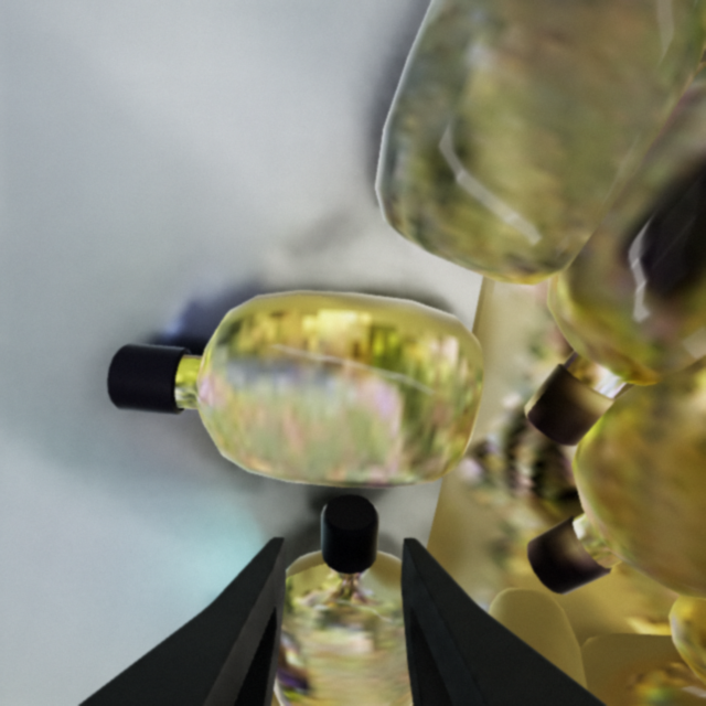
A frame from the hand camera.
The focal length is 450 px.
Question: How far are the gripper fingertips from point (83, 480) in meters? Number only.
Answer: 0.076

Question: closer to the fingers: point (136, 318) or point (71, 637)
Answer: point (136, 318)

